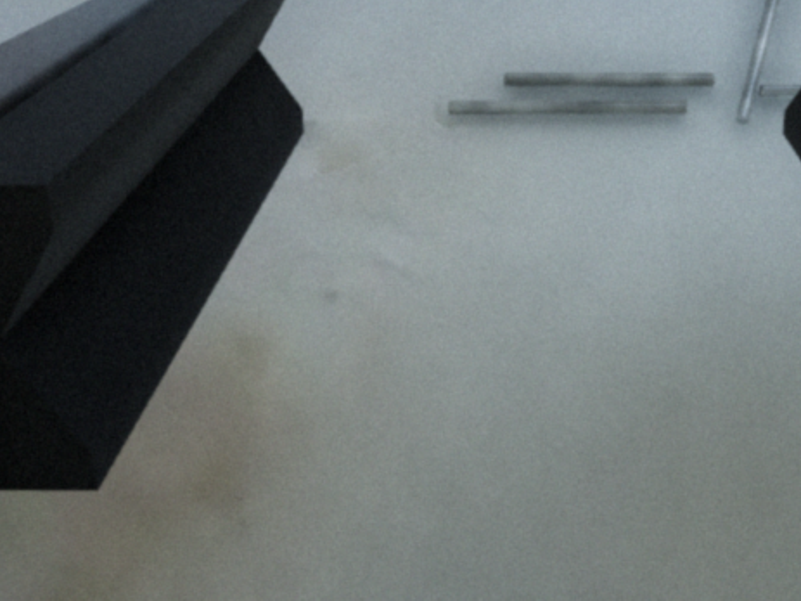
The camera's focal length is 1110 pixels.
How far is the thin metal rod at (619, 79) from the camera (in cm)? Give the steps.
True size ≈ 4.4 cm
Edges: (503, 79), (714, 79)
Size in the image = 714 − 503 = 211 px
Distance from the camera = focal length × true size / size in the image = 1110 × 4.4 / 211 = 23.1 cm
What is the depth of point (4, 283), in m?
0.062
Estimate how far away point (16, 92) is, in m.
0.073
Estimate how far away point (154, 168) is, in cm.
9.1
